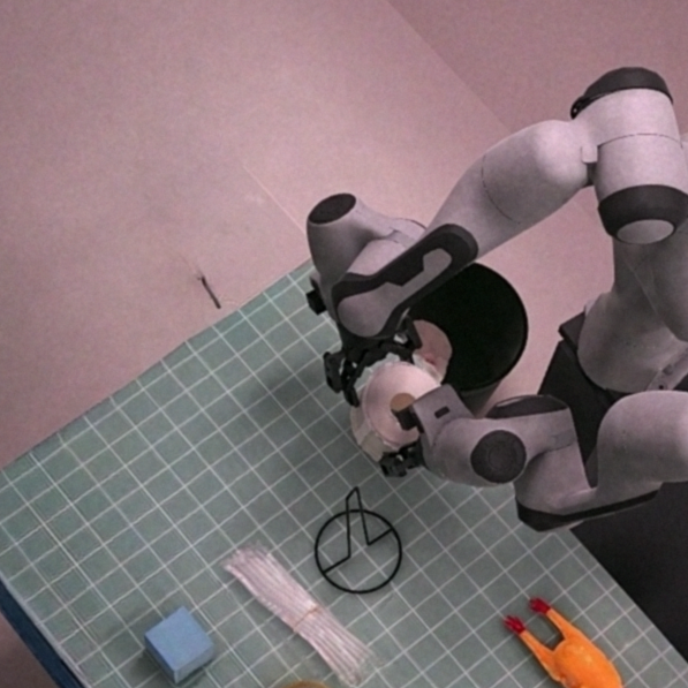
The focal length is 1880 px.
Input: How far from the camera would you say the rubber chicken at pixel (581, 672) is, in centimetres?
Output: 262
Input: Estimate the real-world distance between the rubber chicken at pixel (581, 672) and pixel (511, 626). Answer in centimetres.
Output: 12
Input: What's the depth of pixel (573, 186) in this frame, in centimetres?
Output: 224
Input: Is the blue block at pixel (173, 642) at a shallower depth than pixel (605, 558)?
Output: yes
